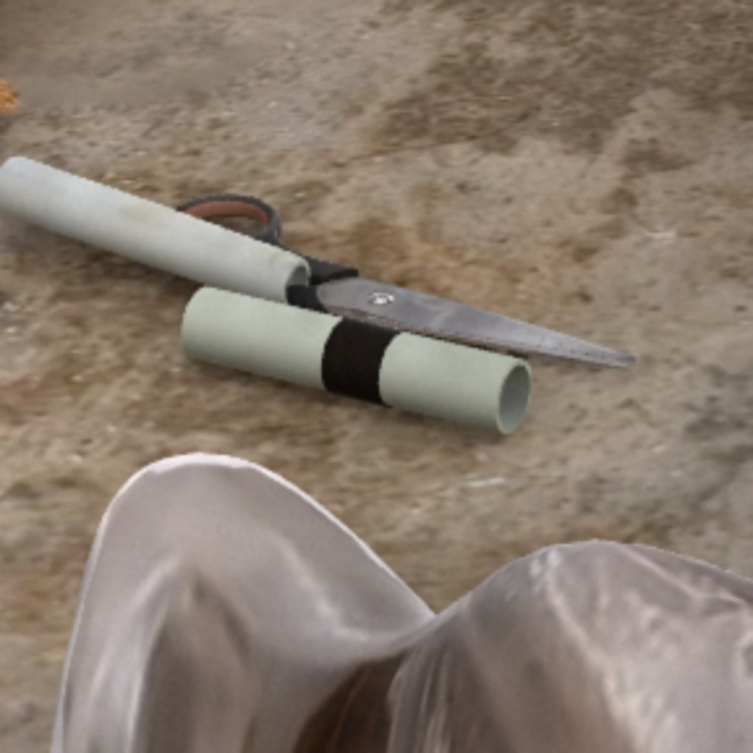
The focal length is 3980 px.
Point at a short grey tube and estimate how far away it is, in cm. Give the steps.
Position in the image: (275, 349)
Opposite edges: (183, 319), (530, 399)
Size in pixels = √((530 − 183)² + (399 − 319)²) = 356 px
Physical size ≈ 8.8 cm
Depth = focal length × physical size ÷ size in pixels = 3980 × 8.8 ÷ 356 = 98.4 cm
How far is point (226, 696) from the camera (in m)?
0.666
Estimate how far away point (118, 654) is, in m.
0.689
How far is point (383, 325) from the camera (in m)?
0.946
